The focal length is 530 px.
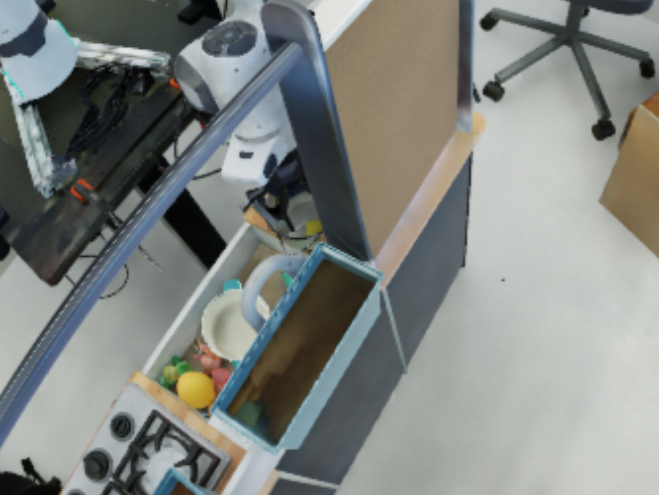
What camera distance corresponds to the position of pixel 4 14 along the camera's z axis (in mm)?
772

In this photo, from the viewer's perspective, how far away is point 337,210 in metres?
0.667

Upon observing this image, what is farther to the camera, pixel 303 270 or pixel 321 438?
pixel 321 438

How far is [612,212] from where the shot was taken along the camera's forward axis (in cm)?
140.9

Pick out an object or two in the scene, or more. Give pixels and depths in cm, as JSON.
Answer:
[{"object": "teal planter box", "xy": [303, 379], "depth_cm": 64.2}]

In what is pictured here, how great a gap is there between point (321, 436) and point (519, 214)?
919mm

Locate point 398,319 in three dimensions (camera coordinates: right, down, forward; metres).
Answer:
(0.133, 0.141, 1.025)

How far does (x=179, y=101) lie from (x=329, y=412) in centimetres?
60.5

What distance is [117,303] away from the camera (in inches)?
62.54

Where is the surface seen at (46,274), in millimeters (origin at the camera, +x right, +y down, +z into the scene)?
(-475, 48, 810)

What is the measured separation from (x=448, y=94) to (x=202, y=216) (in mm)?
650

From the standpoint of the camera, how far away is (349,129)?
1.926ft

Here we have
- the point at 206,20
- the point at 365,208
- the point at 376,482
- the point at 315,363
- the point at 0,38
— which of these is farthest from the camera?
the point at 376,482

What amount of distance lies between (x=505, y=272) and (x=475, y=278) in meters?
0.085

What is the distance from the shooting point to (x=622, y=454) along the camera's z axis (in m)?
1.114

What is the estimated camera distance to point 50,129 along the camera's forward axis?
0.958m

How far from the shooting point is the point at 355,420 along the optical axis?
1.056 meters

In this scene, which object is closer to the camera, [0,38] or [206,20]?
[0,38]
